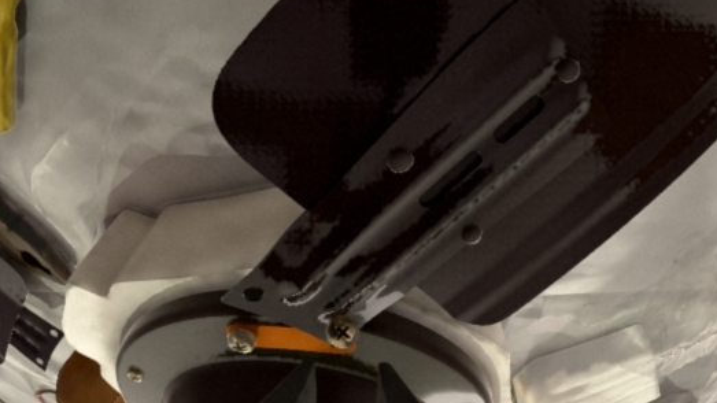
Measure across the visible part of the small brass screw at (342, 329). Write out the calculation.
True size ≈ 1.0 cm
Edge pixels: (342, 315), (342, 349)
Apparent size = 349 − 315 = 34 px
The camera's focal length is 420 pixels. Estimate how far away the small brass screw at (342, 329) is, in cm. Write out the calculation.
Depth = focal length × true size / apparent size = 420 × 1.0 / 34 = 12.4 cm
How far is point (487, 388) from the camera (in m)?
0.17
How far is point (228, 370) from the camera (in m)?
0.15
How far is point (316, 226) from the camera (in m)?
0.10
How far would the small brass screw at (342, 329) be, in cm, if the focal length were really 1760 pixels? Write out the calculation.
Depth = focal length × true size / apparent size = 1760 × 1.0 / 34 = 51.8 cm
